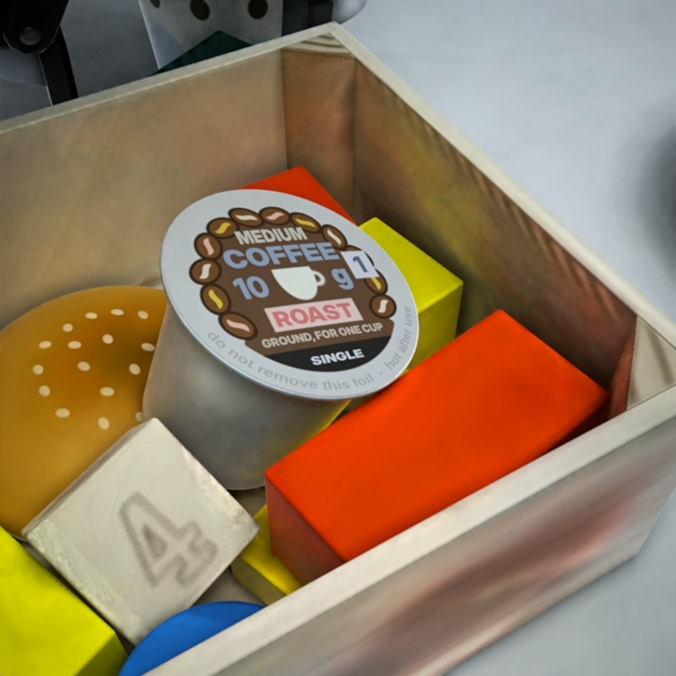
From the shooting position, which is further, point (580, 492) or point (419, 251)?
point (419, 251)

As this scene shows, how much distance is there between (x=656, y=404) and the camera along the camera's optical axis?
0.436 feet

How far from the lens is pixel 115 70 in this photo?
0.312m

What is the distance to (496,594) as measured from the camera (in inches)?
5.82

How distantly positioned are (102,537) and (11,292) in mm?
91

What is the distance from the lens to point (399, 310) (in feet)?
0.534

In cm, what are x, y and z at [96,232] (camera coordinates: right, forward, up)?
(-6.1, 21.2, 2.6)

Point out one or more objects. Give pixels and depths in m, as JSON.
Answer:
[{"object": "white cube block", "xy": [114, 554], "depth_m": 0.145}]

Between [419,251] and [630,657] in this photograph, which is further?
[419,251]

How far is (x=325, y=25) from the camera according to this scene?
20.9 cm

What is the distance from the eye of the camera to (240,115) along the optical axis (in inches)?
8.28

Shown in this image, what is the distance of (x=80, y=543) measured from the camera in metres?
0.143

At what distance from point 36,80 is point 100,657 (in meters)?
0.148

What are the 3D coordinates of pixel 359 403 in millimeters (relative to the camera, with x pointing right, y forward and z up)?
(5, 197, -15)

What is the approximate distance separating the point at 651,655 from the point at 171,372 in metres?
0.110

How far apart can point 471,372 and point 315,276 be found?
3.4 cm

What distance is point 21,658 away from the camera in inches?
5.40

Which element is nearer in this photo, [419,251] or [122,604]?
[122,604]
